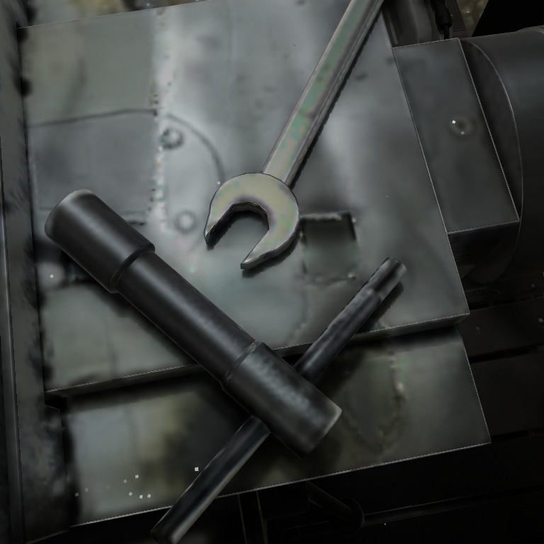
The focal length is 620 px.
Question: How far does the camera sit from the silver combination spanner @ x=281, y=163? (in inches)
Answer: ~8.3 inches

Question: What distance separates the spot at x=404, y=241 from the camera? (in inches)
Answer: ~8.2 inches

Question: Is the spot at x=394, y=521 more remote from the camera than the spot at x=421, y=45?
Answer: yes

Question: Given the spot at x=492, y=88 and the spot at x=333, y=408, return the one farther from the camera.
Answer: the spot at x=492, y=88

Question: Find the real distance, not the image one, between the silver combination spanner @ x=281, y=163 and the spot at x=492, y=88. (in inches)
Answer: ~3.2 inches

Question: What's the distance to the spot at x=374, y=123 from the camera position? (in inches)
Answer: ~8.8 inches

